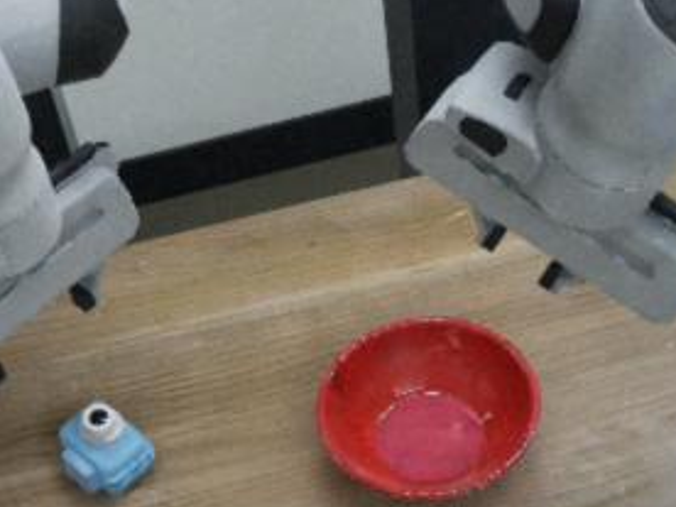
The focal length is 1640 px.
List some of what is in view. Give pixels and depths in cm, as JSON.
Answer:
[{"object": "red dish", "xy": [449, 373], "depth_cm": 128.4}]

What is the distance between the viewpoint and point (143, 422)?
4.261 ft

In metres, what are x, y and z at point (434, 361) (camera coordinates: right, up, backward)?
(0.075, -0.084, -1.285)

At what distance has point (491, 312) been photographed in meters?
1.337

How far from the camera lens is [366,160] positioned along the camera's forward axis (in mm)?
2664

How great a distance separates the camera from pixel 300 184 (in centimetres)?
264.4

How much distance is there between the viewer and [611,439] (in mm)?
1248

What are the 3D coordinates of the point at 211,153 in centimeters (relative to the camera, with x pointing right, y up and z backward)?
(-20.0, 15.9, -260.0)

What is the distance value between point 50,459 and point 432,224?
0.380m

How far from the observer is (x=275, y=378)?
4.313 feet

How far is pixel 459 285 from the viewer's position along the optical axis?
135.9 centimetres

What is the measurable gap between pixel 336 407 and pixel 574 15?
449mm

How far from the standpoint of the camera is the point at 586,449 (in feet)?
4.082
